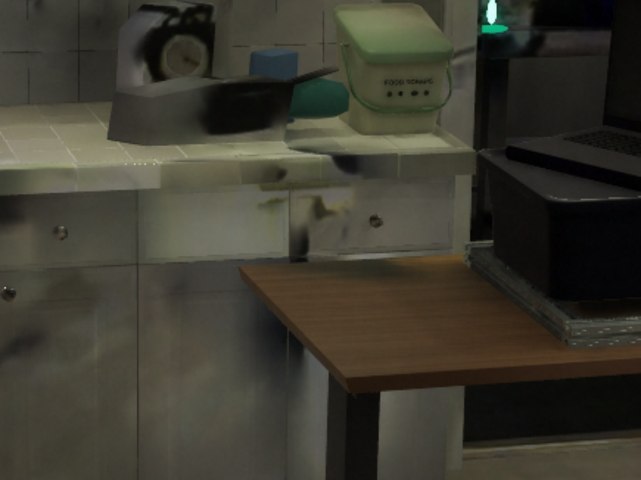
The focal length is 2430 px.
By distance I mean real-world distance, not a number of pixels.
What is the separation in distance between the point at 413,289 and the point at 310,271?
197 millimetres

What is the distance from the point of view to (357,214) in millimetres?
4945

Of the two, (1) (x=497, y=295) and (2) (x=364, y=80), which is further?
(2) (x=364, y=80)

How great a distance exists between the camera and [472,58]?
555.7cm

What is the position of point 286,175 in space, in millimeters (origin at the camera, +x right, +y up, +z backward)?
(-68, 128, -4860)

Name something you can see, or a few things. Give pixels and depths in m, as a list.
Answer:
- pail (391, 50): 5.002 m

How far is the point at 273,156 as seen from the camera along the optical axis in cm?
485.5

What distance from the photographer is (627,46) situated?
4236 mm

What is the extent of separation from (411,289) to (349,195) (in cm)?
85.9

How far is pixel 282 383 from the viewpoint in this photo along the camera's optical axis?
196.76 inches

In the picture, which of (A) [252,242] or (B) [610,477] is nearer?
(A) [252,242]

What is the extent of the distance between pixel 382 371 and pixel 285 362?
133.3 centimetres

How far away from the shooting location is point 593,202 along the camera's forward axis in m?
3.832

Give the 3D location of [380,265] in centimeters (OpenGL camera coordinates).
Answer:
(10.5, -4.5, -422.9)

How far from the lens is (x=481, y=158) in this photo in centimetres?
411.8

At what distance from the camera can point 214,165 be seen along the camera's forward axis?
4.815 meters

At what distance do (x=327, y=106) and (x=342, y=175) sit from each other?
0.672ft

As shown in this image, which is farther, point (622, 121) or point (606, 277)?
point (622, 121)
